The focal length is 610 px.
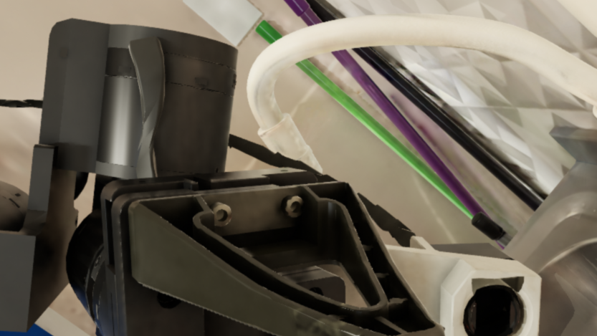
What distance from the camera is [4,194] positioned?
0.859 ft

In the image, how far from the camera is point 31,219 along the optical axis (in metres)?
0.229

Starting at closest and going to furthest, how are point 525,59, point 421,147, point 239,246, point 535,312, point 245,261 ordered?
point 245,261, point 239,246, point 535,312, point 525,59, point 421,147

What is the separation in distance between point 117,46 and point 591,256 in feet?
1.956

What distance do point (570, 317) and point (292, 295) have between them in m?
0.670

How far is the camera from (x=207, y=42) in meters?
0.239

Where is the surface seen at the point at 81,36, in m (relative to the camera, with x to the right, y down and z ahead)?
(-0.082, -0.050, 0.238)

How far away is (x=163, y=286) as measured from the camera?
0.140 metres

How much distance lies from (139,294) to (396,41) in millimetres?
225

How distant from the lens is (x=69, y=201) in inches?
10.75

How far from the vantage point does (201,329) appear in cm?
16.3

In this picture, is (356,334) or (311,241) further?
(311,241)

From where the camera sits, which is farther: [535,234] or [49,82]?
[535,234]

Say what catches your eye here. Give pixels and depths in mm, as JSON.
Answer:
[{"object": "black-capped pole", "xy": [488, 225], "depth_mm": 889}, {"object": "purple broom handle", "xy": [457, 186], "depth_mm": 1030}, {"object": "green broom handle", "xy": [422, 170], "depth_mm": 1101}, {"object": "black mop handle", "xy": [387, 74], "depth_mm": 990}]

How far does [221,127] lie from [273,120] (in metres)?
0.143

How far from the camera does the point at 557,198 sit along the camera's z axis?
0.738 m

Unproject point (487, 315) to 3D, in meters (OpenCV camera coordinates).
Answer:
(0.069, 0.054, 0.217)

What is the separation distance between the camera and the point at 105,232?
171mm
